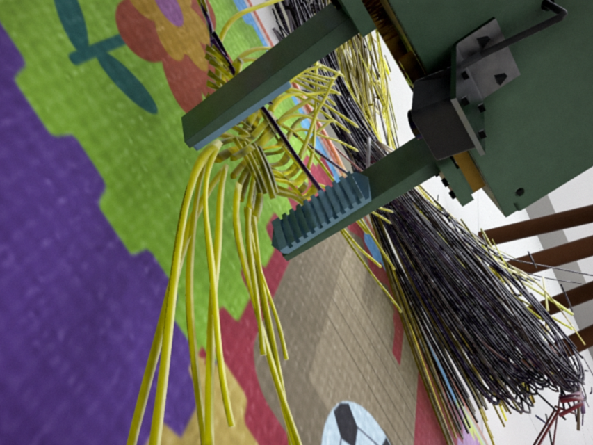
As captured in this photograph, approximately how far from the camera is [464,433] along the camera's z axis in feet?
2.14

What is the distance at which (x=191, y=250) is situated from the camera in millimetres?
244

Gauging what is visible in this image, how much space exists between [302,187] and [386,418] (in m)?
0.20

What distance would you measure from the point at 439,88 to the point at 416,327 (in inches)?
15.65

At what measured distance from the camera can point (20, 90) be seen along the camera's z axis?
0.27m

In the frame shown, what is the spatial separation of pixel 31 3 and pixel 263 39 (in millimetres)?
288

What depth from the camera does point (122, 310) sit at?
27.7cm

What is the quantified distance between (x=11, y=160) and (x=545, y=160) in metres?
0.22

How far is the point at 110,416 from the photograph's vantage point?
0.25 metres

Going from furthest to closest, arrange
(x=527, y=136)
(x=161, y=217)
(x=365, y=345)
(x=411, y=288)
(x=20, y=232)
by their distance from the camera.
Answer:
(x=411, y=288)
(x=365, y=345)
(x=161, y=217)
(x=527, y=136)
(x=20, y=232)

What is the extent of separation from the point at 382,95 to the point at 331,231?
0.45 m

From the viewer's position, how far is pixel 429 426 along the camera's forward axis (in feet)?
1.87

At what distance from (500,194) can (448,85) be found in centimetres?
7.4

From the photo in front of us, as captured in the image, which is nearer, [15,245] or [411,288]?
[15,245]

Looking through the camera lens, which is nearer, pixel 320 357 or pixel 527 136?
pixel 527 136

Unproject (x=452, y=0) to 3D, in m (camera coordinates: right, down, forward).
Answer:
(0.056, -0.081, 0.247)

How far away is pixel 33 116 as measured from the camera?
0.28 m

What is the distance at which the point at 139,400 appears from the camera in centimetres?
19.2

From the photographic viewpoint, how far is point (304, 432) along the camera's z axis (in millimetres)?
373

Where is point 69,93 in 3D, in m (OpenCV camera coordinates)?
(-0.099, -0.057, 0.302)

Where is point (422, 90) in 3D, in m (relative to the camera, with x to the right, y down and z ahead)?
(0.046, -0.049, 0.250)

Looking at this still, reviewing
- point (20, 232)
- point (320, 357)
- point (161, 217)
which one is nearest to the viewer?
point (20, 232)

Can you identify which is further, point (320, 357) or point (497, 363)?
point (497, 363)
